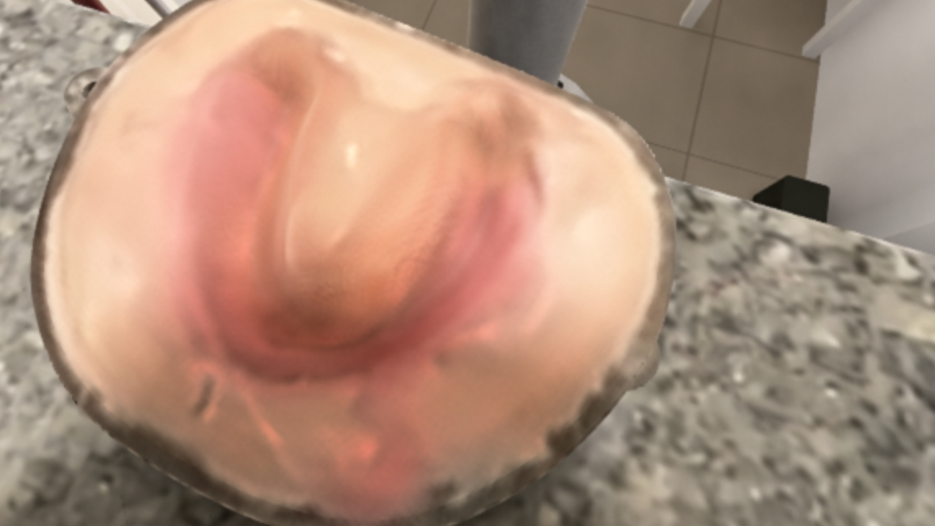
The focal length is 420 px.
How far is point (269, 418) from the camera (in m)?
0.062
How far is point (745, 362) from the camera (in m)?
0.099
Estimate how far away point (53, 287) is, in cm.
7.0
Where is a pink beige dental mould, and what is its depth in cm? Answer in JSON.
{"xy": [334, 244], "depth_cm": 7.0}
